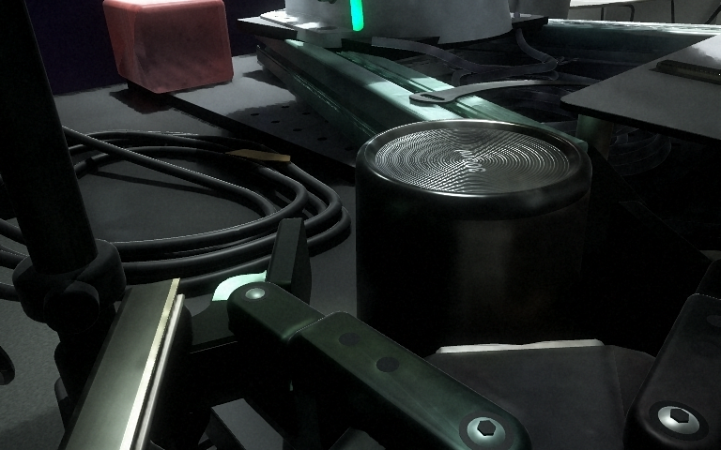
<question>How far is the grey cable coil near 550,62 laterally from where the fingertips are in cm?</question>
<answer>Probably 8.9 cm right.</answer>
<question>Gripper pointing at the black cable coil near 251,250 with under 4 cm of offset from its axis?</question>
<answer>no</answer>
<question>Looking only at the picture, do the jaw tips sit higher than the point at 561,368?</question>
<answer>Yes.</answer>
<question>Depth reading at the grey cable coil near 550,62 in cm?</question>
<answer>That's 32.8 cm.</answer>
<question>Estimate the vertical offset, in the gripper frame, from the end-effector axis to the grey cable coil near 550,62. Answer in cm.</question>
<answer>Go 1.7 cm up.</answer>
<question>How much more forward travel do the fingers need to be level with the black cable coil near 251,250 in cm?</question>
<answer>Something like 3.9 cm.</answer>
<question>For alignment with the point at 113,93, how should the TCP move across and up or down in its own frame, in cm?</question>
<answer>Go 24.3 cm left and 3.7 cm down.</answer>
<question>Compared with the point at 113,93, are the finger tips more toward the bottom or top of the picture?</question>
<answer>The finger tips are closer to the bottom edge than the point at 113,93.</answer>
